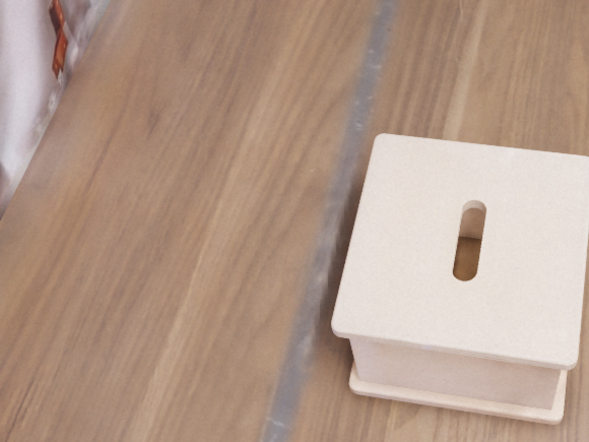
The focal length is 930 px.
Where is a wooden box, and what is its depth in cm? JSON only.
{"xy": [440, 323], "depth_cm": 56.2}
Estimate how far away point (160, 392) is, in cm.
66.8
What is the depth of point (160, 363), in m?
0.68
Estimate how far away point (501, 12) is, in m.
0.84
